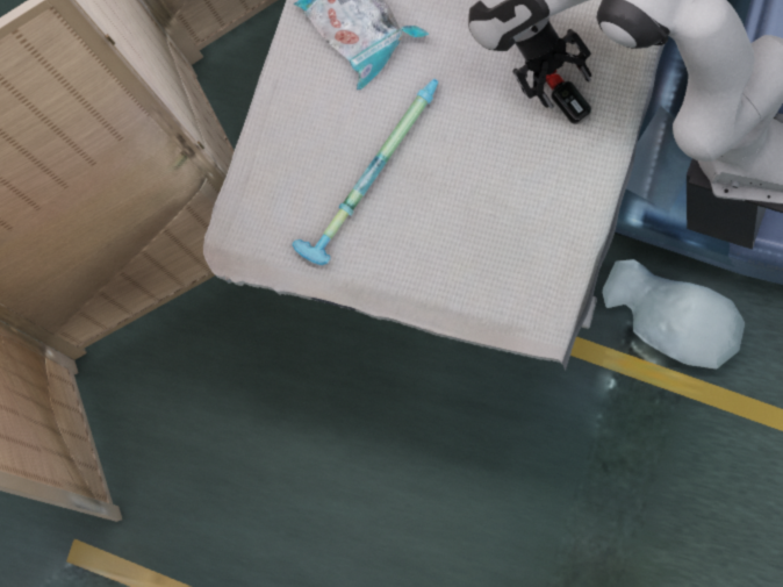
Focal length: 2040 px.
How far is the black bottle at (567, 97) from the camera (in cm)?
398.7
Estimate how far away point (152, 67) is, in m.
3.81
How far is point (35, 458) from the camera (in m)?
4.06
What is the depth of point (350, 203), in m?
3.88
